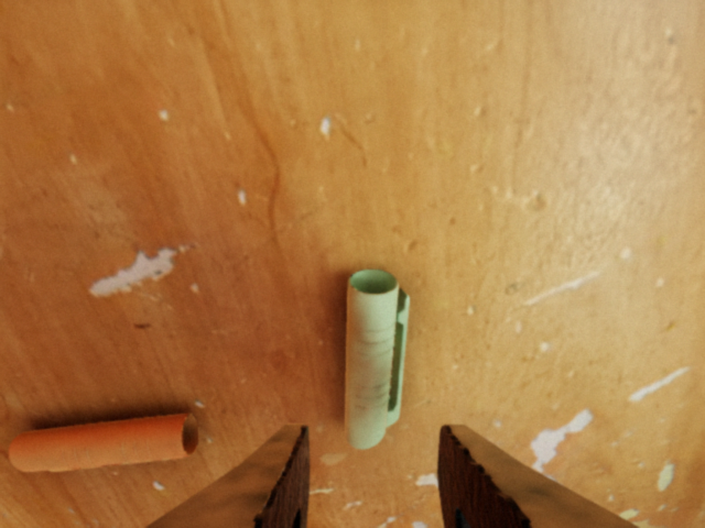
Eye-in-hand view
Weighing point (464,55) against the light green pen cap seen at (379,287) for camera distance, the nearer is point (464,55).
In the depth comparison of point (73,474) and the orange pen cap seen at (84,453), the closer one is the orange pen cap seen at (84,453).
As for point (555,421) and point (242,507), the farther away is point (555,421).
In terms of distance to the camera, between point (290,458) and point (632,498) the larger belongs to point (632,498).
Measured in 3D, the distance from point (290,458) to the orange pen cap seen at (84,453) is 4 inches.
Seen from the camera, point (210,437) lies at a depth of 6 inches.
